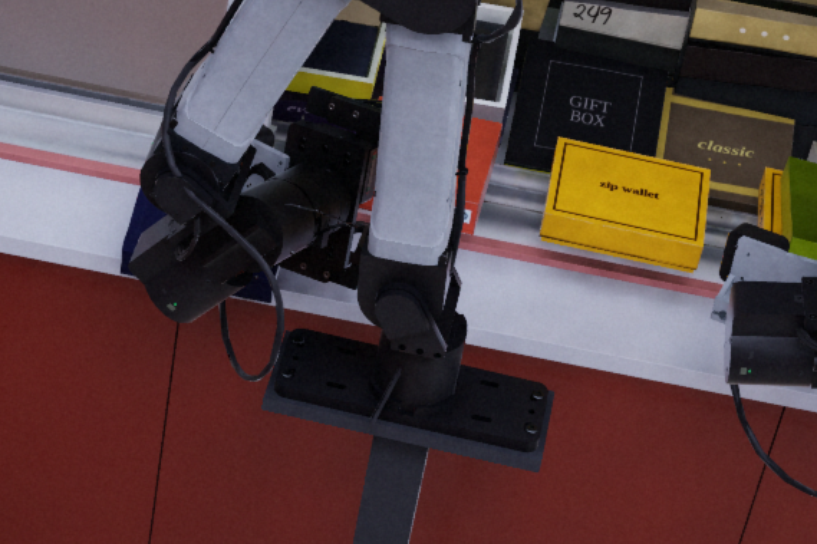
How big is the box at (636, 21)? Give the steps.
Physical size ≈ 10.6 cm
Edges: (562, 7), (685, 31)
Apparent size = √((685 - 562)² + (31 - 7)²) = 125 px
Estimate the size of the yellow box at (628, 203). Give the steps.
Physical size ≈ 12.8 cm
Edges: (548, 186), (706, 220)
Apparent size = √((706 - 548)² + (220 - 186)²) = 162 px
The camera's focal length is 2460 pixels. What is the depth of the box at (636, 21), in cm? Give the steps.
Distance from the camera = focal length · physical size / apparent size = 2460 · 10.6 / 125 = 208.6 cm
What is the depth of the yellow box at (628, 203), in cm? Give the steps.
Distance from the camera = focal length · physical size / apparent size = 2460 · 12.8 / 162 = 194.4 cm
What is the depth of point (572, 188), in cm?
196.4
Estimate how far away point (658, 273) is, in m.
2.00
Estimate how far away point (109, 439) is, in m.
2.05
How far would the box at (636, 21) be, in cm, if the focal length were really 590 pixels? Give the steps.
Distance from the camera = focal length · physical size / apparent size = 590 · 10.6 / 125 = 50.0 cm
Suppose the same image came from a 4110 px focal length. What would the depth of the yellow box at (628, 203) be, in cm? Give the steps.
Distance from the camera = focal length · physical size / apparent size = 4110 · 12.8 / 162 = 324.7 cm
